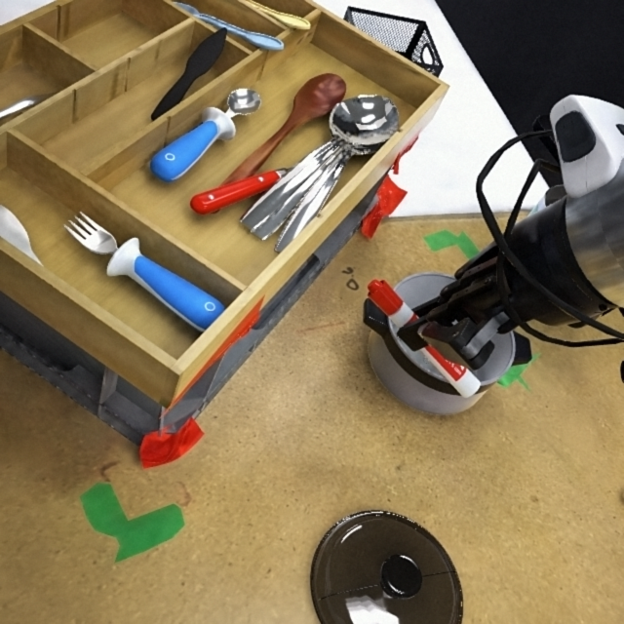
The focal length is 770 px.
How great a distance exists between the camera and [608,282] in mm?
432

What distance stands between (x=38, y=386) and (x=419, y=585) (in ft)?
1.075

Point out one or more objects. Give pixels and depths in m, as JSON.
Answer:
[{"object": "serving spoon", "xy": [361, 125], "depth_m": 0.709}, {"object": "black mesh basket", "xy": [416, 35], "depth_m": 1.022}, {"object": "small fork", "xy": [177, 290], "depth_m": 0.517}, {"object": "dark utensil", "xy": [202, 53], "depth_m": 0.672}, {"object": "wooden spoon", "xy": [314, 104], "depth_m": 0.715}, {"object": "blue handled utensil", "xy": [183, 155], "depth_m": 0.599}]

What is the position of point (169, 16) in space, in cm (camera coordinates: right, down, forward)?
(-13.0, -26.9, 70.0)

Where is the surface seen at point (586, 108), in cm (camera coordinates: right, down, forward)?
(16.0, -11.9, 44.8)

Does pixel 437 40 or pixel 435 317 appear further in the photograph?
pixel 437 40

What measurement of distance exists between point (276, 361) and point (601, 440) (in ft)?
1.068

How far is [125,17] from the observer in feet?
2.372

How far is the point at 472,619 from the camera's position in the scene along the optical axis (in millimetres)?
592

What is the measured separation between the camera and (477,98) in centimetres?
104.9

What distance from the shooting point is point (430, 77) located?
2.453ft

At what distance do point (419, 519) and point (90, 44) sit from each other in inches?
19.70

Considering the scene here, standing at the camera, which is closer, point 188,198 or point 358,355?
point 188,198

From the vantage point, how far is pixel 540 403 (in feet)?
2.453

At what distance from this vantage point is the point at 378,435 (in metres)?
0.669

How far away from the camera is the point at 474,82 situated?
107.3cm

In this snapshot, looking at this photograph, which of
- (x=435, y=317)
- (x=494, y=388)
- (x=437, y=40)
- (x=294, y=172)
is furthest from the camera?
(x=437, y=40)

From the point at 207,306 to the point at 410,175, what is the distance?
444mm
